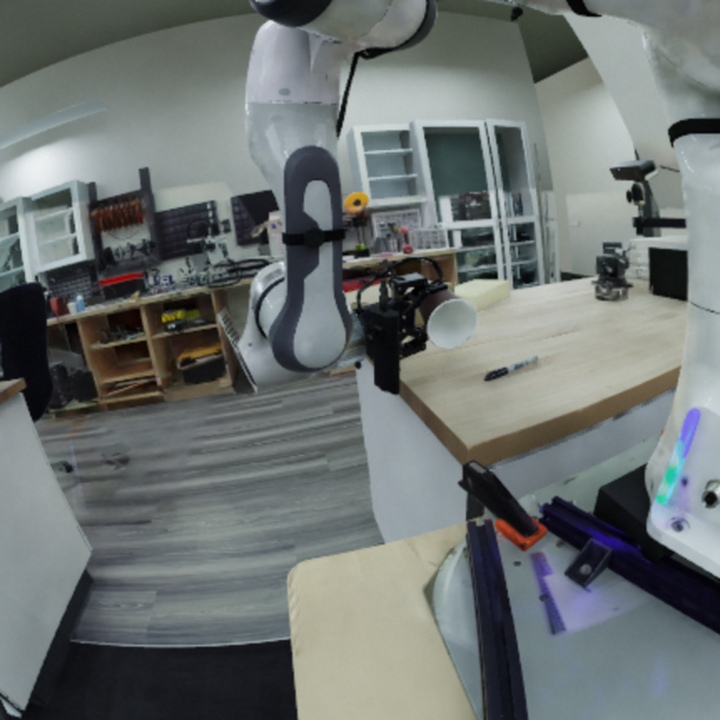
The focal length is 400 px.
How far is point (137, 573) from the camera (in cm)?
127.4
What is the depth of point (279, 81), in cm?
35.2
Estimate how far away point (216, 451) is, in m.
2.27
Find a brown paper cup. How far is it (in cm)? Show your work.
Position in the image: (450, 319)
Edge pixels: (440, 290), (459, 345)
Apparent span = sqrt((459 - 440)^2 + (345 - 290)^2) = 58 px
Real span: about 9.6 cm
Depth = focal length * real span / apparent span = 400 * 9.6 / 58 = 66.2 cm
